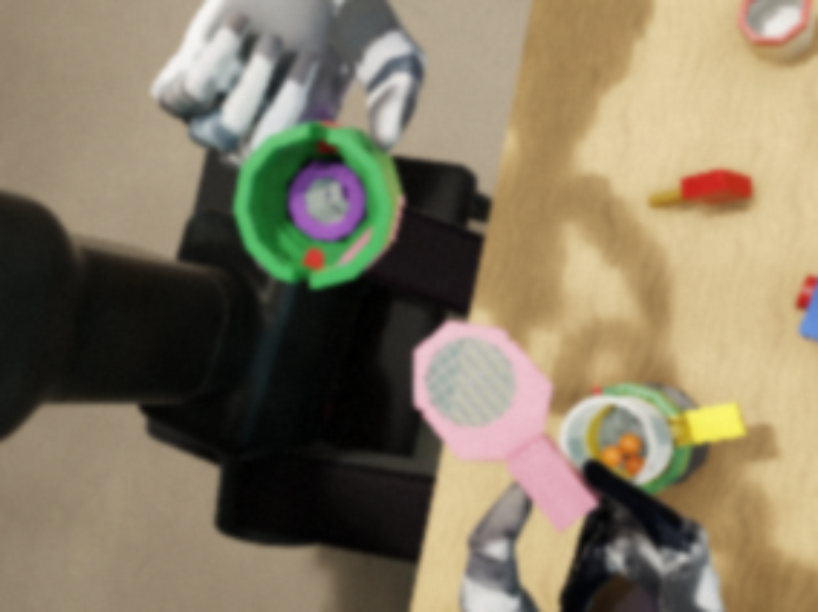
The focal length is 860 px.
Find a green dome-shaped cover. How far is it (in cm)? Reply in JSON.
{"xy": [252, 212], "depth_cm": 34.3}
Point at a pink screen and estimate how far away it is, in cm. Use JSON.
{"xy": [487, 368], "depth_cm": 32.4}
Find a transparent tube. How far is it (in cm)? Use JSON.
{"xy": [325, 194], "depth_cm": 38.0}
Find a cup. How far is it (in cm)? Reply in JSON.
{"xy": [790, 21], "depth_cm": 52.0}
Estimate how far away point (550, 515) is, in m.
0.312
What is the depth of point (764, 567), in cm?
50.6
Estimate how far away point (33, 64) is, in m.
2.121
